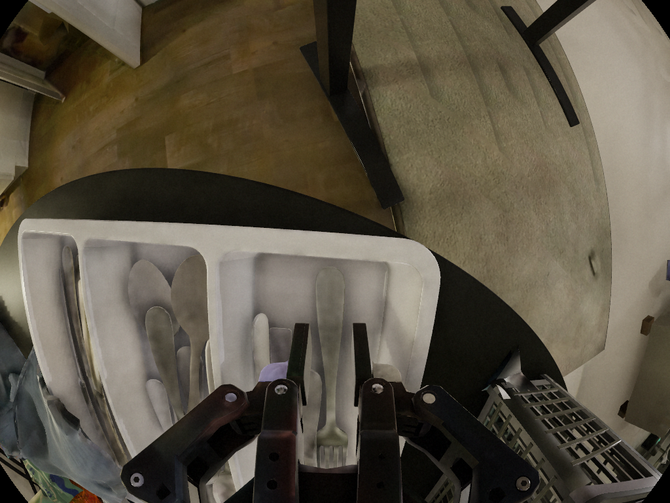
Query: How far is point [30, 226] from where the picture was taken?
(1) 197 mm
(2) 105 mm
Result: 2
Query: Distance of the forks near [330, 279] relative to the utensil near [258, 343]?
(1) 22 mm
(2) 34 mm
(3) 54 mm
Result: 3
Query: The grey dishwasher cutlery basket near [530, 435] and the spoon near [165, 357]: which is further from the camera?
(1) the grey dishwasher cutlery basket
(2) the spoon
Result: 2
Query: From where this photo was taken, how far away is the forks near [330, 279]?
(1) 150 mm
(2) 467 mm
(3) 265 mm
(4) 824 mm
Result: 1
